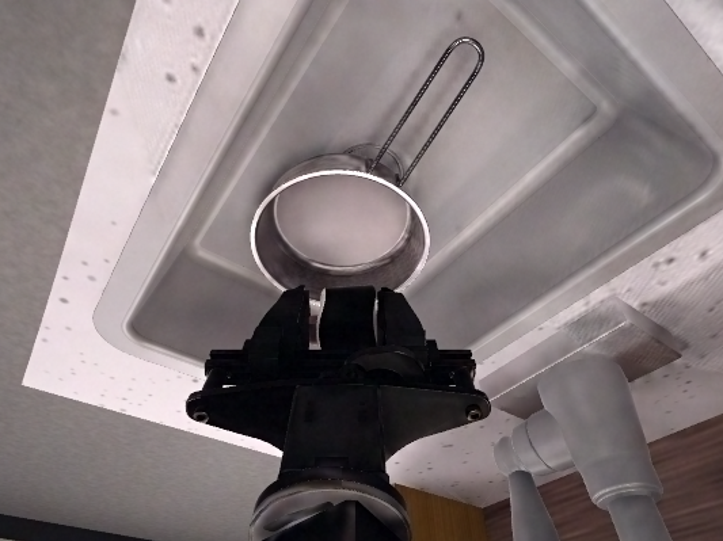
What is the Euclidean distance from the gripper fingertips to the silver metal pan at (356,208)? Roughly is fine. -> about 0.07 metres
